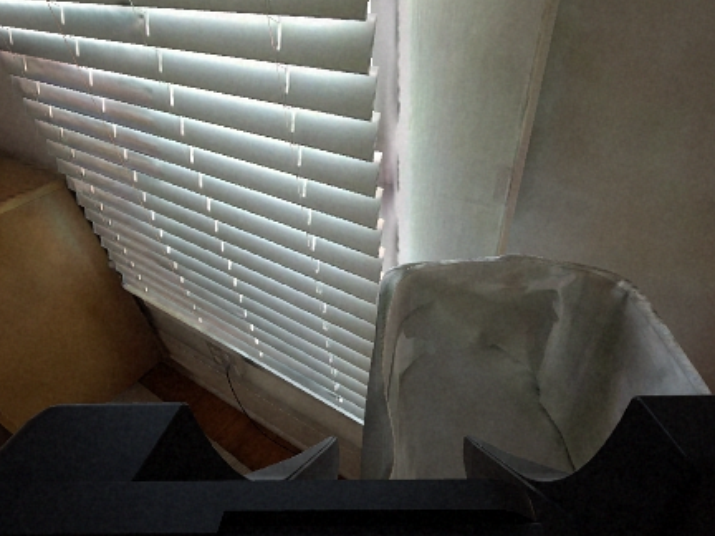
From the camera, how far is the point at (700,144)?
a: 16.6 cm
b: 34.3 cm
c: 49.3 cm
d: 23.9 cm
b
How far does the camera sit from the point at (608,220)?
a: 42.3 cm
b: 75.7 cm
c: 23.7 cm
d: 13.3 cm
a
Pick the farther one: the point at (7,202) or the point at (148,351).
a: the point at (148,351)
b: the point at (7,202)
a
